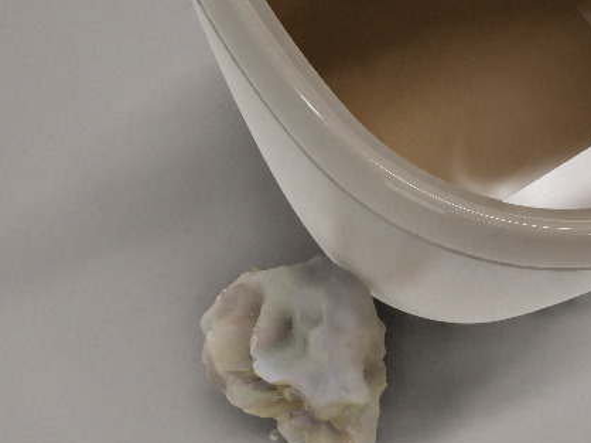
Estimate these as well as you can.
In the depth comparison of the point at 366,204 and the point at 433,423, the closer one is the point at 366,204.
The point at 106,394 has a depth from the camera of 10 inches.
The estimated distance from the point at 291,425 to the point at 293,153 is 4 inches.
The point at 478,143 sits 10 inches from the camera.
